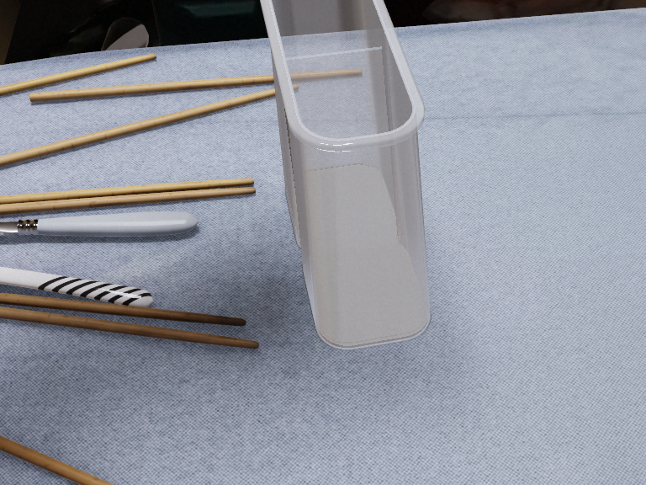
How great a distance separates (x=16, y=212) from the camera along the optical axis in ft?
1.933

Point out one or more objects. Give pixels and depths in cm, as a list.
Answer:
- clear plastic utensil holder [373, 182]: 41.5 cm
- brown wooden chopstick [59, 470]: 46.1 cm

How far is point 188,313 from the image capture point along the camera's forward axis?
20.69 inches

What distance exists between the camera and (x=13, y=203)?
594 millimetres

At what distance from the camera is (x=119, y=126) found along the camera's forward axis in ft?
2.093

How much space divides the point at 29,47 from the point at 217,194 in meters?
0.832

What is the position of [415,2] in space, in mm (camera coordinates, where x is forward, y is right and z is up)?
(1348, 135, 348)

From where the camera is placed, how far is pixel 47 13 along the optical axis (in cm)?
136.6

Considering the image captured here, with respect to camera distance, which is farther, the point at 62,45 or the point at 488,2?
the point at 62,45

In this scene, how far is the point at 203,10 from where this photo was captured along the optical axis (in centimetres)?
115.1

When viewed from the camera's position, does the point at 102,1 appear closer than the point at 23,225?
No

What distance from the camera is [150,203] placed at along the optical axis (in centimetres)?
59.3

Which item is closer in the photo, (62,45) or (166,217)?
(166,217)

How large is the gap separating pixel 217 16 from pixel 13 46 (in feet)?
1.118

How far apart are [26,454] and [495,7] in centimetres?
89.6

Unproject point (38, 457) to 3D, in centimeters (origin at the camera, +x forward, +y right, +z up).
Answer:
(46.5, -14.3, -10.8)

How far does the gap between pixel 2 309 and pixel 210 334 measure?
123 millimetres

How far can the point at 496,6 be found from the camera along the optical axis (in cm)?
117.7
